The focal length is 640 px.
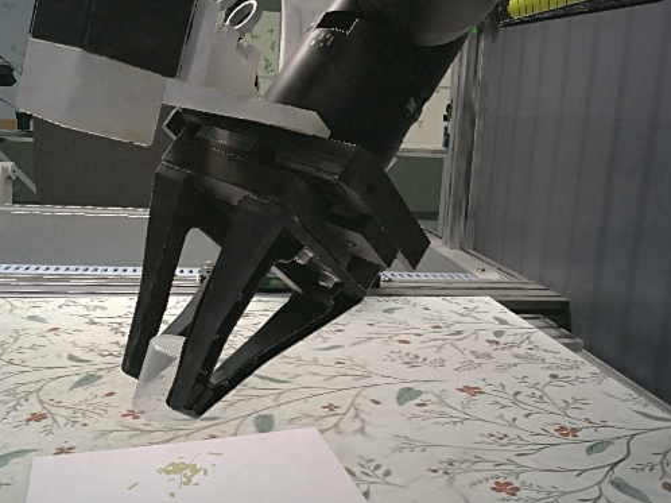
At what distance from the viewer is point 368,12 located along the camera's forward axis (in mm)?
238

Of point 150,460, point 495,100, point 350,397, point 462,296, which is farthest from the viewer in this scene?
point 495,100

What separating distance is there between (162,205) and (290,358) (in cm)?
29.7

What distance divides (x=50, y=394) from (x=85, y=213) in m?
0.763

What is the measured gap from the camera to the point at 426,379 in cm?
48.7

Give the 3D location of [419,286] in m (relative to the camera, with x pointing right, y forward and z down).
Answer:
(0.099, 0.763, 0.041)

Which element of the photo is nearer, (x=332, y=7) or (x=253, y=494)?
(x=332, y=7)

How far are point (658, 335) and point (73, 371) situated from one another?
0.505m

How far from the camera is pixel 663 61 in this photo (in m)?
0.592

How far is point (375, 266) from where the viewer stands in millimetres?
250

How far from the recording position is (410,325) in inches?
24.04

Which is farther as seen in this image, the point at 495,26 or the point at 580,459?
the point at 495,26

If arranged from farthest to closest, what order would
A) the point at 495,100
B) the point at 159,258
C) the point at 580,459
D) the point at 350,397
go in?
1. the point at 495,100
2. the point at 350,397
3. the point at 580,459
4. the point at 159,258

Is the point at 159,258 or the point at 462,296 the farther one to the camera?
the point at 462,296

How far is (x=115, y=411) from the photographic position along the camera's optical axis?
406 mm

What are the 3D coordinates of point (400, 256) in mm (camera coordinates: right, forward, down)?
(24, 237, 2)

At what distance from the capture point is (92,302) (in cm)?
62.2

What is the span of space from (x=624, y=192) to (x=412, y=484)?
43.0 cm

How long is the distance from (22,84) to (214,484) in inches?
8.99

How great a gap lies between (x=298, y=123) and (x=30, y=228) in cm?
89.1

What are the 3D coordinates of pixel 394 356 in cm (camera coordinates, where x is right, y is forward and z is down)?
(4.8, 52.9, 8.6)

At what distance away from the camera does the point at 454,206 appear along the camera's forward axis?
991 millimetres

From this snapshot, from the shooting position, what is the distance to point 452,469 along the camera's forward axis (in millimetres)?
363
